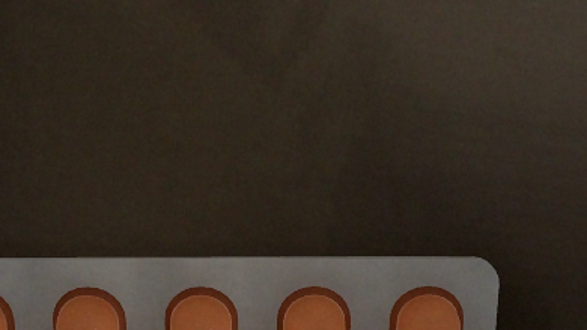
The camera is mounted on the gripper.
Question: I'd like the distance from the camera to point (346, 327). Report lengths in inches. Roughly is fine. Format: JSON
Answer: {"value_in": 4}

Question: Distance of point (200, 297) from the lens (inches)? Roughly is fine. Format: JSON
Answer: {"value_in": 4}

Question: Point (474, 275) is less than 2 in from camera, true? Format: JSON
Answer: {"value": false}

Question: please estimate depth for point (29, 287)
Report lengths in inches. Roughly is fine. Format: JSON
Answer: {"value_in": 4}

